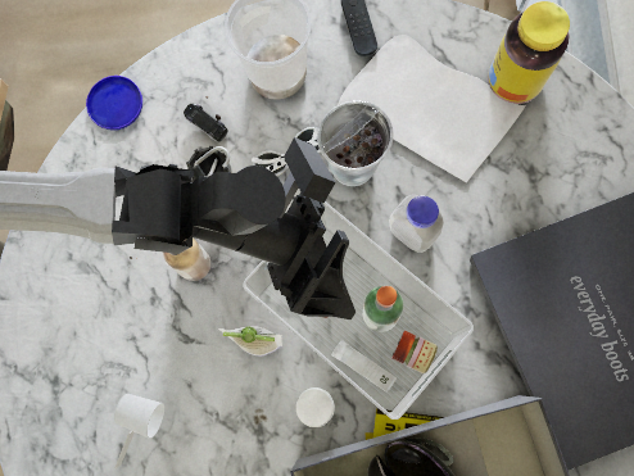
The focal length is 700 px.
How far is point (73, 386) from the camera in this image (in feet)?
3.201

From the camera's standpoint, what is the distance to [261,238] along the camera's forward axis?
0.718 metres

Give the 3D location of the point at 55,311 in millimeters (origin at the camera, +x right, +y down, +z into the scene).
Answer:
(-380, 106, 1002)

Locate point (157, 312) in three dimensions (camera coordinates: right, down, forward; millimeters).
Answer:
(-230, 107, 995)

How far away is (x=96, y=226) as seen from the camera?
2.121 feet

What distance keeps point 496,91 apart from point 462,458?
0.524 meters

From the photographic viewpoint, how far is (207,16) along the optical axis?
1917 millimetres

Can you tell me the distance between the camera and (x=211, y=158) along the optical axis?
0.842m

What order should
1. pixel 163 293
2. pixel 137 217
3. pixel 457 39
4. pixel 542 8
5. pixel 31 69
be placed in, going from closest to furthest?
pixel 137 217 < pixel 542 8 < pixel 163 293 < pixel 457 39 < pixel 31 69

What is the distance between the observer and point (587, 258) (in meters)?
0.951

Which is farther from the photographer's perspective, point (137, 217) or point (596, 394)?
point (596, 394)

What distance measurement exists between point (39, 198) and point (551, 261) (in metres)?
0.659

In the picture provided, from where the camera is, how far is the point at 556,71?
1053 mm

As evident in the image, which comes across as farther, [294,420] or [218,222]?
[294,420]

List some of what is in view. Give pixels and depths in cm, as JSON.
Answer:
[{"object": "small blue-capped bottle", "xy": [419, 243], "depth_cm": 92.9}, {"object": "grey box lid", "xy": [619, 325], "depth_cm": 92.9}, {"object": "small white cylinder", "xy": [148, 418], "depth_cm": 91.4}, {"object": "translucent plastic tub", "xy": [267, 22], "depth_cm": 102.3}, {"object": "white paper", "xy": [420, 84], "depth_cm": 105.4}, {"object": "cup", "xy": [348, 114], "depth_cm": 92.3}]

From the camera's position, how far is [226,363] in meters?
0.974

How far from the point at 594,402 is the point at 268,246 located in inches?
19.52

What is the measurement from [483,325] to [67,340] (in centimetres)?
59.2
